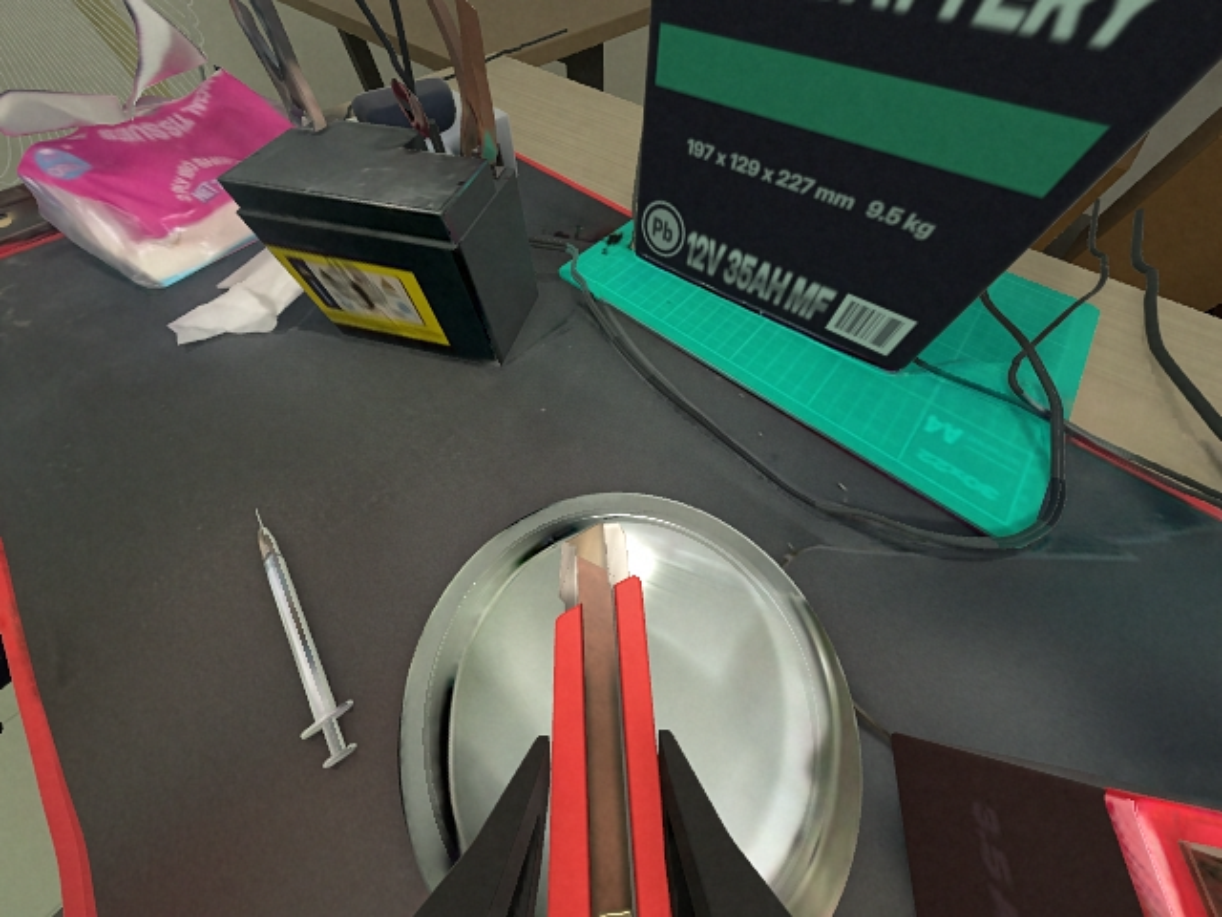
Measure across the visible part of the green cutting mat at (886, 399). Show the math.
Actual size ~ 29.8 cm
Edges: (611, 234), (1044, 494)
Apparent size = sqrt((1044 - 611)**2 + (494 - 234)**2) = 505 px
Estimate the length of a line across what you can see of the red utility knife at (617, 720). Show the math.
Actual size ~ 2.8 cm
Edges: (552, 720), (654, 720)
Apparent size = 654 - 552 = 102 px
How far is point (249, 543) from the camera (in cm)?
16.9
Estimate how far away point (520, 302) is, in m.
0.222
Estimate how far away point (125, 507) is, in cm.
17.8
